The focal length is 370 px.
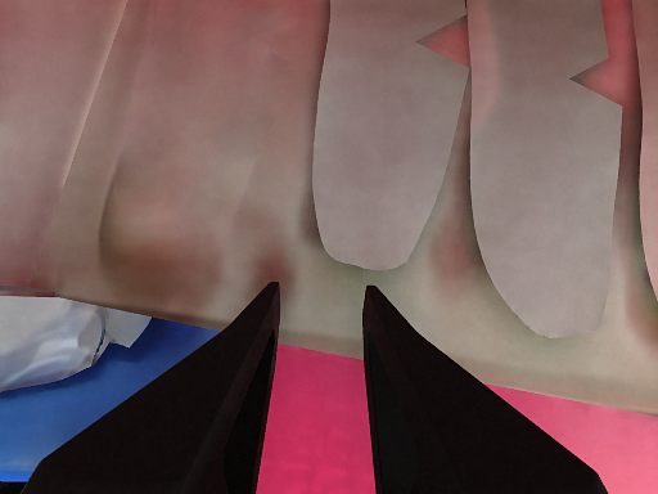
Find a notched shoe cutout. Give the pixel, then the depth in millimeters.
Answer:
(368, 187), 148 millimeters

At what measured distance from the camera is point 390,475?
90 millimetres

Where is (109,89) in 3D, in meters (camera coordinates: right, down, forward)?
(-0.096, -0.069, 0.161)

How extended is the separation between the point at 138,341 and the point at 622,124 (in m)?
0.48

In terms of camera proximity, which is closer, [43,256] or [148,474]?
[148,474]

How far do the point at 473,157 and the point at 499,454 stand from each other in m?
0.13

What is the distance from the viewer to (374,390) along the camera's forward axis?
101 mm

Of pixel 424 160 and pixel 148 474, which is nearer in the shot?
pixel 148 474

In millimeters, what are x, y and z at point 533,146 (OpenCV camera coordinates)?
(86, -42, 153)

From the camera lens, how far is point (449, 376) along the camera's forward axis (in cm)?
6.7

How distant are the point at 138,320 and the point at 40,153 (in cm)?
30.3

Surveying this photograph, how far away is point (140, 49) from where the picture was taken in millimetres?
164

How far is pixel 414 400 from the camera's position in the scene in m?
0.06

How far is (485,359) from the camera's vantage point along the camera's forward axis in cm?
14.8

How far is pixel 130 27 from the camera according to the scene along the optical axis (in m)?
0.17

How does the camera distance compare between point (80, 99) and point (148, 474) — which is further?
point (80, 99)

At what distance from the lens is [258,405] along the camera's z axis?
0.320ft

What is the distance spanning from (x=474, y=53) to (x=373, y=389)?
0.491 feet
